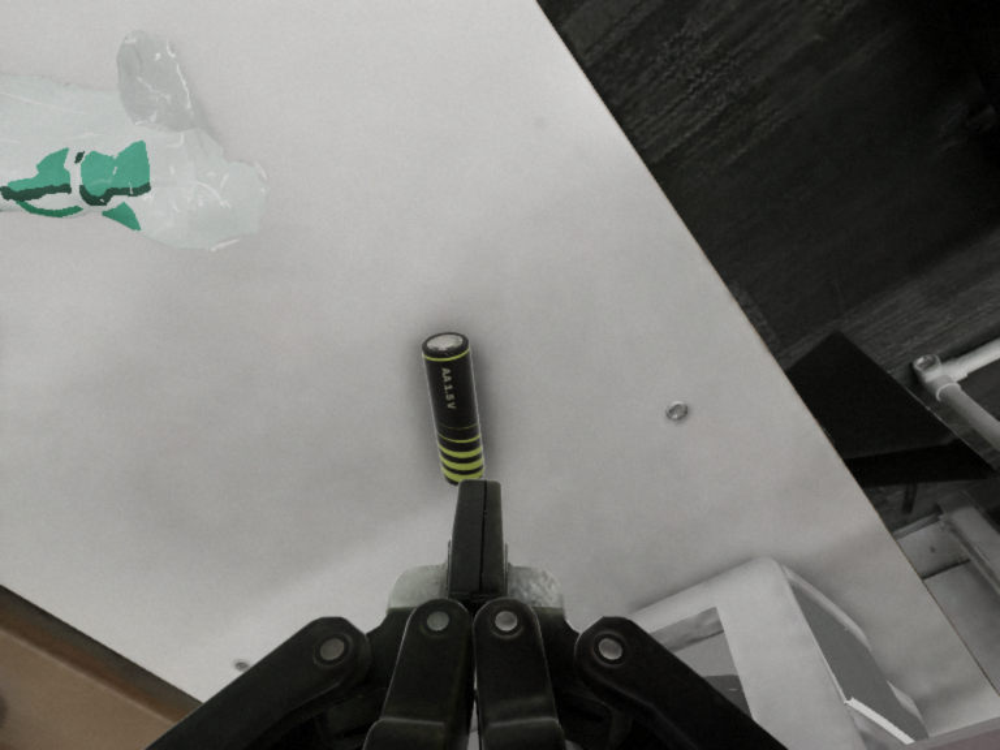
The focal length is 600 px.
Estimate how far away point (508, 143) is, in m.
0.15
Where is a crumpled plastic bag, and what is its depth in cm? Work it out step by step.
Pixel: (107, 141)
Opposite edges: (135, 30), (135, 230)
Size in pixels = 230 - 30 = 200 px
True size ≈ 4.5 cm
Depth = focal length · true size / size in pixels = 600 · 4.5 / 200 = 13.5 cm
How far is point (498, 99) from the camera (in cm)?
14.9
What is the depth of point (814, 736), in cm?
17.1
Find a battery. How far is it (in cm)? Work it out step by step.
Pixel: (456, 387)
Opposite edges: (432, 411), (476, 404)
Size in pixels = √((476 - 432)² + (411 - 404)²) = 45 px
True size ≈ 1.4 cm
Depth = focal length · true size / size in pixels = 600 · 1.4 / 45 = 18.7 cm
